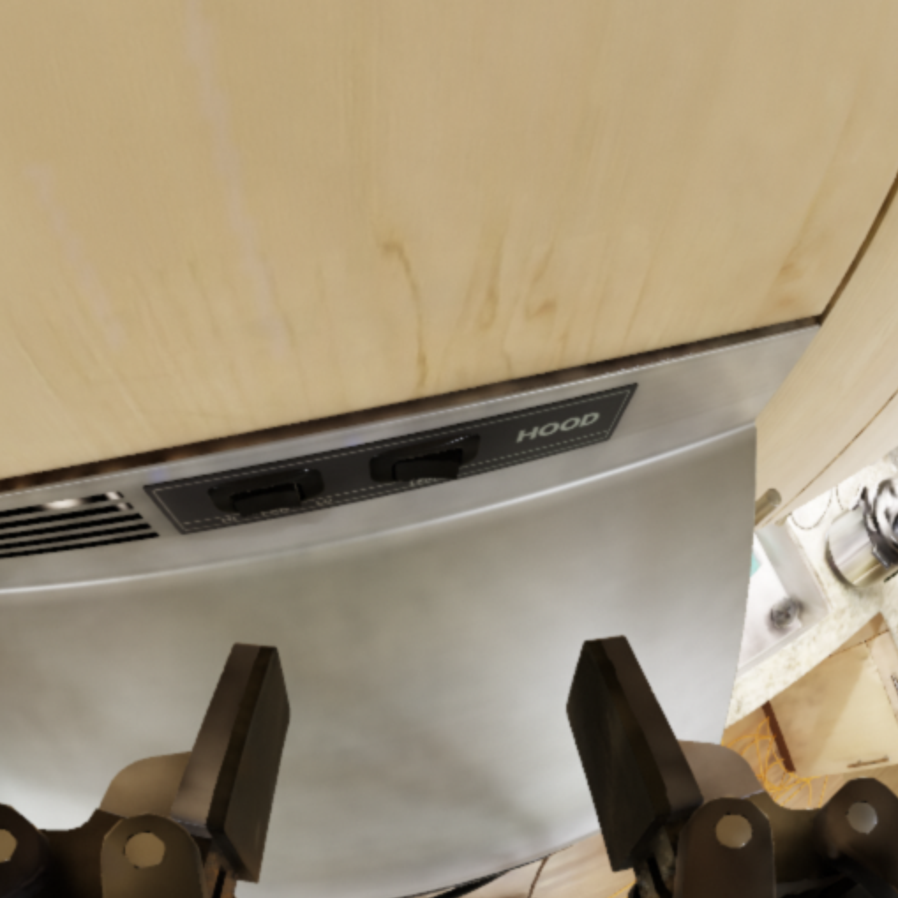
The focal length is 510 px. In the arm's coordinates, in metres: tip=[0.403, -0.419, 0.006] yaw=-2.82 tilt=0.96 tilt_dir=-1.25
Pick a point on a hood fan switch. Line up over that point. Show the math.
Hood fan switch: pixel (290, 494)
Where the gripper would land: (418, 705)
Gap right in the image ≈ -0.035 m
Gap up in the image ≈ 0.049 m
Image right, in the arm's axes = (cos(yaw), sin(yaw)) = (cos(-2.82), sin(-2.82)) = (-0.949, -0.316)
Image up, in the arm's axes = (-sin(yaw), cos(yaw)) = (0.316, -0.949)
Move = gap right * image right + gap up * image up = -0.035 * (-0.949, -0.316) + 0.049 * (0.316, -0.949) = (0.049, -0.035) m
New position = tip + move = (0.403, -0.419) + (0.049, -0.035) = (0.452, -0.454) m
Length of the move = sqrt(0.049^2 + (-0.035)^2) = 0.060 m
Lined up before the move (within 0.02 m)? 0.060 >= 0.02, so no
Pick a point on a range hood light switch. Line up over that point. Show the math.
Range hood light switch: pixel (413, 468)
Where the gripper would land: (418, 705)
Gap right in the image ≈ -0.002 m
Gap up in the image ≈ 0.059 m
Image right, in the arm's axes = (cos(yaw), sin(yaw)) = (cos(-2.82), sin(-2.82)) = (-0.949, -0.316)
Image up, in the arm's axes = (-sin(yaw), cos(yaw)) = (0.316, -0.949)
Move = gap right * image right + gap up * image up = -0.002 * (-0.949, -0.316) + 0.059 * (0.316, -0.949) = (0.021, -0.055) m
New position = tip + move = (0.403, -0.419) + (0.021, -0.055) = (0.424, -0.474) m
Length of the move = sqrt(0.021^2 + (-0.055)^2) = 0.059 m
Lined up before the move (within 0.02 m)? 0.059 >= 0.02, so no
